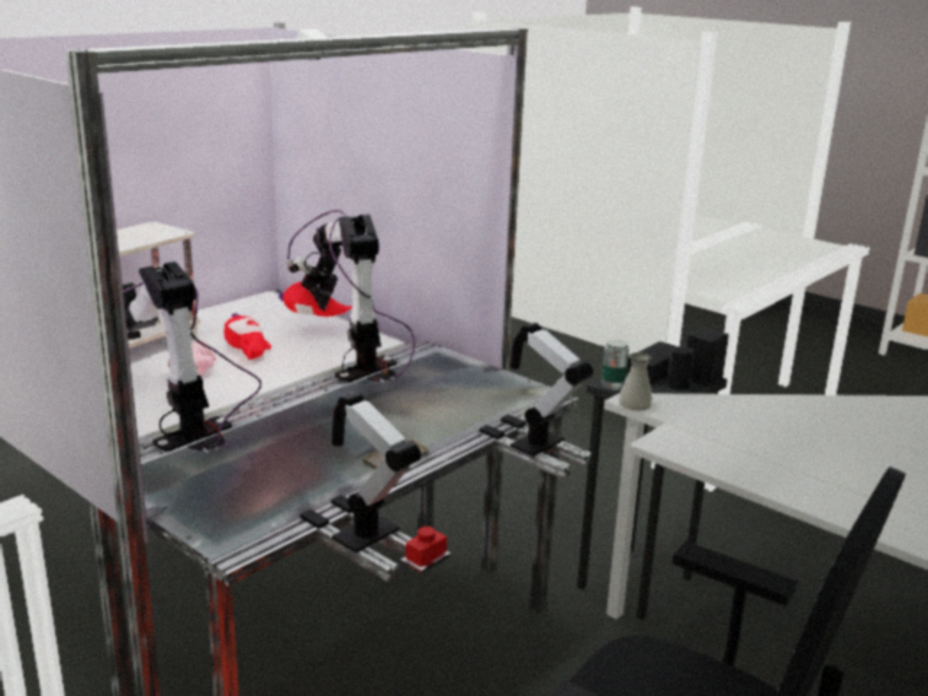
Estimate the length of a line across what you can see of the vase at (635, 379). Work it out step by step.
Real span ≈ 16.5 cm
Endpoints: (635, 352), (635, 410)
Apparent span = 410 - 352 = 58 px
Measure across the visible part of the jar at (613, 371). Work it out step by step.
Real span ≈ 15.1 cm
Endpoints: (612, 389), (617, 339)
Apparent span = √((617 - 612)² + (389 - 339)²) = 50 px
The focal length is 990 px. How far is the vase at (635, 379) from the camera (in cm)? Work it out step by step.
Distance from the camera = focal length · real span / apparent span = 990 · 16.5 / 58 = 281.6 cm
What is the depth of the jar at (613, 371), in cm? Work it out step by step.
Distance from the camera = focal length · real span / apparent span = 990 · 15.1 / 50 = 299.0 cm
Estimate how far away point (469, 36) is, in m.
2.525
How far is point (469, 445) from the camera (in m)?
2.551
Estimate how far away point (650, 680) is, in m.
2.155
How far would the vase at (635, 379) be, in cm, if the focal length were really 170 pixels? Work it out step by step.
Distance from the camera = focal length · real span / apparent span = 170 · 16.5 / 58 = 48.4 cm
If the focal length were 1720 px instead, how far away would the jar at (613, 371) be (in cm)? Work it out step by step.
Distance from the camera = focal length · real span / apparent span = 1720 · 15.1 / 50 = 519.4 cm
